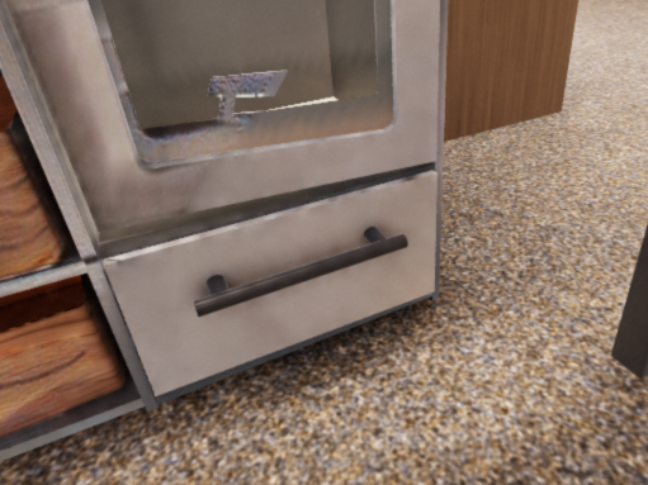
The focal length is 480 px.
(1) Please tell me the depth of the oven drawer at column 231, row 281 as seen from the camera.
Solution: 43.4 cm.
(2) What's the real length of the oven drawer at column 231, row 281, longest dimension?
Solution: 31.2 cm.
